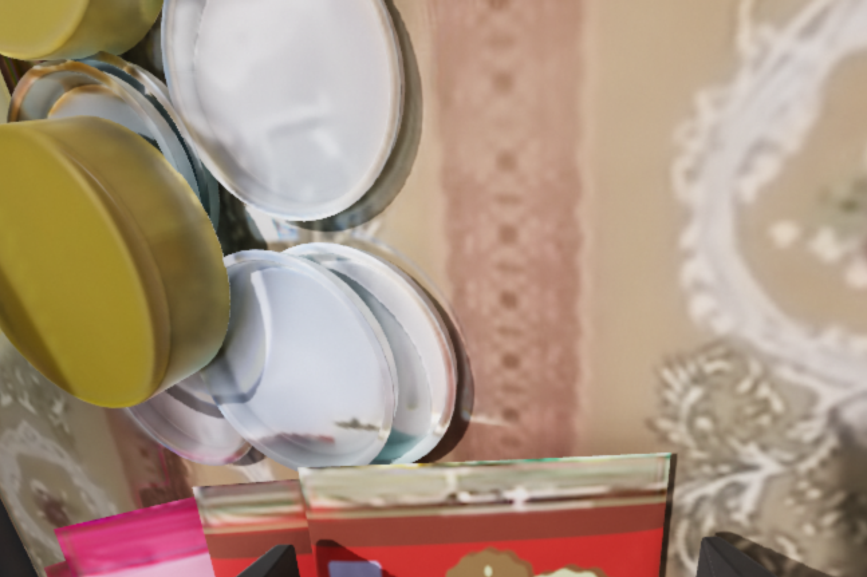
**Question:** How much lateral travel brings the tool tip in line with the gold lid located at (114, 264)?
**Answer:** Left: 2.7 inches.

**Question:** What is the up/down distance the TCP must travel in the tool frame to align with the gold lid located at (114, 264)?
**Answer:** Up: 1.9 inches.

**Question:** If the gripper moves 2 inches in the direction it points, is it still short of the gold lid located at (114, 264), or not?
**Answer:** Nope.

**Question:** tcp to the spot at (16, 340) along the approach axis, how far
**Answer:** 1.5 inches.

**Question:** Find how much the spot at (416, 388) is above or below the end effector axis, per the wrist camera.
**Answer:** Up: 0.7 inches.

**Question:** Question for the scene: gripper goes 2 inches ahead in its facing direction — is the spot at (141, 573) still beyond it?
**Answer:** Nope.

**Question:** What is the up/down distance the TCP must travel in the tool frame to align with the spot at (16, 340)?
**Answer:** Up: 1.0 inches.

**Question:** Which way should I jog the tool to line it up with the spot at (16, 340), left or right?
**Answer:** Left.

